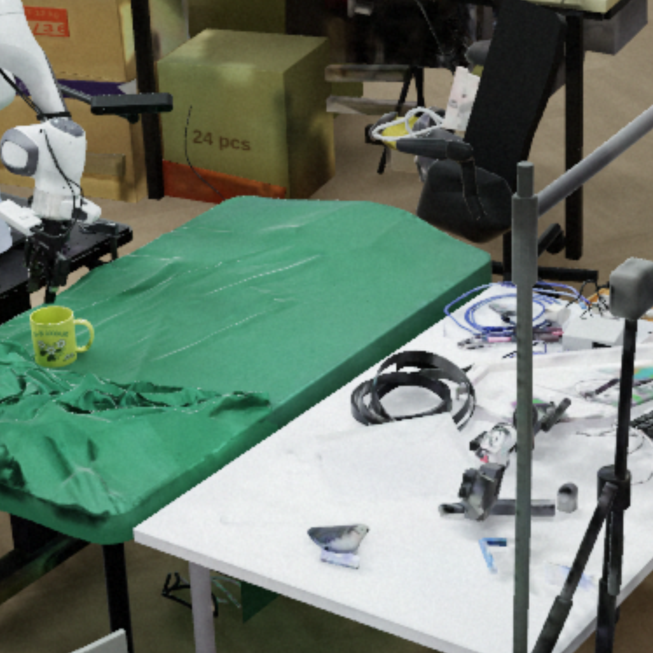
> Report the depth value at the black coiled strip at (430,371). Round it. Say it as you would aloud.
four hundred fifty-three centimetres
> Report the depth value at pixel (74,93). Round it. Say it as you would aloud.
five hundred sixteen centimetres
> Report the depth value at pixel (543,205). Round it. Say it as you would aloud.
three hundred twenty-six centimetres
> Report the depth value at the yellow mug at (60,320). Round it. Say it as you would aloud.
four hundred sixty-nine centimetres
> Report the depth value at pixel (617,556). Round it. Say it as you would aloud.
three hundred sixty-seven centimetres
> Report the depth value at pixel (397,652). Round it. Say it as you would aloud.
five hundred one centimetres
> Which is the closer of the two, pixel (608,531) or pixel (276,641)?
pixel (608,531)
